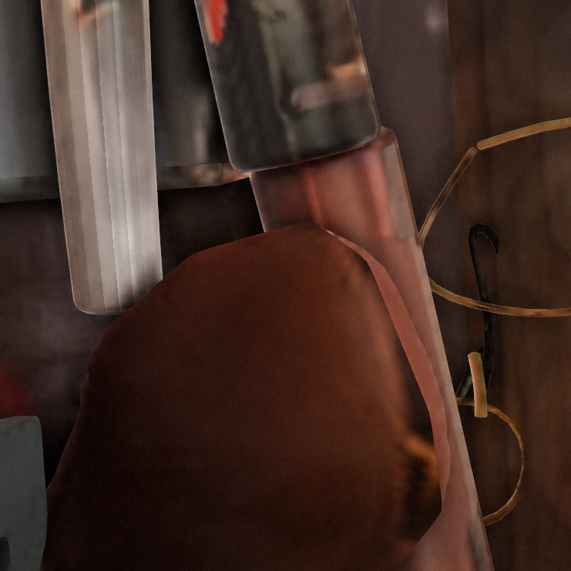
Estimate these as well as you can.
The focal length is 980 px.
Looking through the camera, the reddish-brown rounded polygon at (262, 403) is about 107 millimeters away.
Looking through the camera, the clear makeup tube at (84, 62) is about 109 millimeters away.
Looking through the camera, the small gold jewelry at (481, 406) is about 144 millimeters away.
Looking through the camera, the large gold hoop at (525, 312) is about 140 millimeters away.
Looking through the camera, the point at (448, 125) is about 153 millimeters away.
